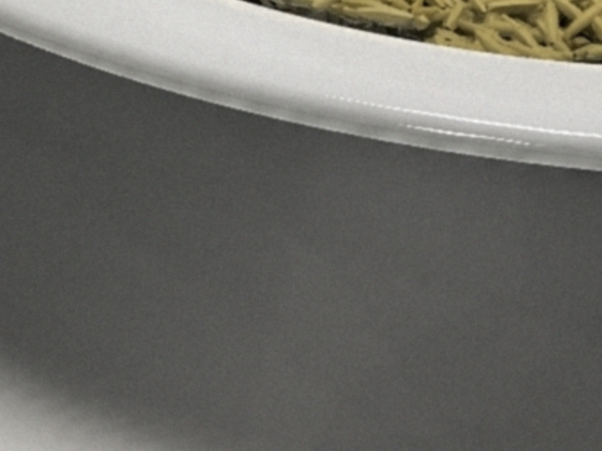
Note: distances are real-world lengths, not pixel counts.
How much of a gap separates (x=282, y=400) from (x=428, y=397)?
0.02 meters

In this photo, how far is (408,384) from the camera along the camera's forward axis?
0.12 m

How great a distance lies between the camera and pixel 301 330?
12.8 cm

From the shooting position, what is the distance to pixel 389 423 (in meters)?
0.12

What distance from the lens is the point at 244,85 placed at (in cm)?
9.6

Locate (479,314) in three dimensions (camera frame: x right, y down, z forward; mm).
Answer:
(20, 10, 129)

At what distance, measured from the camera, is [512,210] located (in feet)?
0.45

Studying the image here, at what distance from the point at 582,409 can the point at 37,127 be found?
0.250 ft

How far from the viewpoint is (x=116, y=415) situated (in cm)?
12.3

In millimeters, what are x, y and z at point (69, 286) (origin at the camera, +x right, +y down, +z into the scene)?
(-27, 7, 132)

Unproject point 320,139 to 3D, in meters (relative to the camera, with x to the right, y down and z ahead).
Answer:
(0.003, -0.011, 0.145)

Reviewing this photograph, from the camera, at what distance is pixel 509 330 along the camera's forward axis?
0.13 meters

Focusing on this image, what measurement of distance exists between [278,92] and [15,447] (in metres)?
0.05

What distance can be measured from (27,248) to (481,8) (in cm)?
6.0

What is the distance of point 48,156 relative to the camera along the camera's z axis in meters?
0.14

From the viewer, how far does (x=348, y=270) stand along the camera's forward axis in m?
0.13
